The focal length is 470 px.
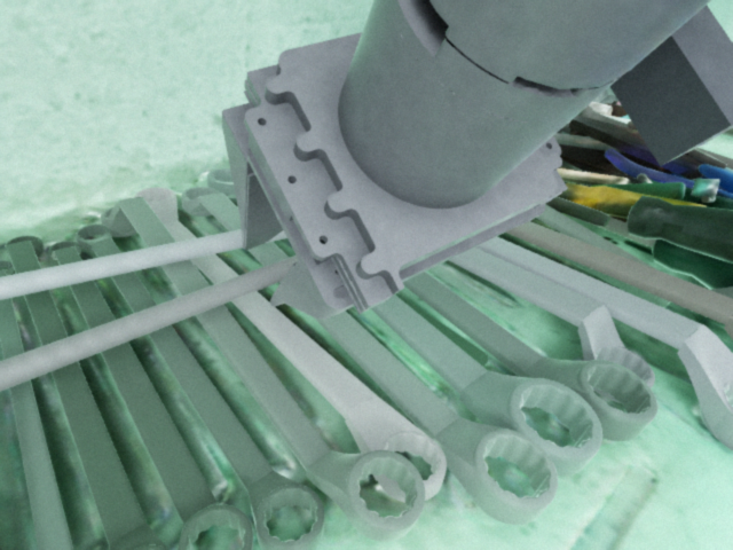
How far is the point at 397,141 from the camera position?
118 millimetres

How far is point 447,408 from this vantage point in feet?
0.61

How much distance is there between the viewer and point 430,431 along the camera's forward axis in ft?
0.58

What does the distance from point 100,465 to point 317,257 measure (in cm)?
10.0

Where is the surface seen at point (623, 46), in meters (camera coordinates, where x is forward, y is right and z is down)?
(0.080, 0.044, -0.039)

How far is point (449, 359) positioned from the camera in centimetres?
20.7

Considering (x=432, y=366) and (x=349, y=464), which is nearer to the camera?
(x=349, y=464)

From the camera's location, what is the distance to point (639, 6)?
71 mm

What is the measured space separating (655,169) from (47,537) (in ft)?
1.36

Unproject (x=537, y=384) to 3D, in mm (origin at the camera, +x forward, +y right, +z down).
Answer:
(181, 66, 42)

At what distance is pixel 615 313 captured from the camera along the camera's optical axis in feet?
0.73

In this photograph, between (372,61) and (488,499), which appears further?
(488,499)

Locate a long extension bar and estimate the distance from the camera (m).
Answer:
[196,248], 0.225 m

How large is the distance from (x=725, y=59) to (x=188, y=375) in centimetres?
21.7

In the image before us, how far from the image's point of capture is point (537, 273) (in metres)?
0.25

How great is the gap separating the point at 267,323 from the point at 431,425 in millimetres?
84

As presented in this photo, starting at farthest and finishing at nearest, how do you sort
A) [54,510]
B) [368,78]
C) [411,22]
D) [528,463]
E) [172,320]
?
[172,320] → [528,463] → [54,510] → [368,78] → [411,22]

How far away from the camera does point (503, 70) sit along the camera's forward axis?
0.09 metres

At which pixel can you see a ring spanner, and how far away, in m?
[638, 273], 0.252 m
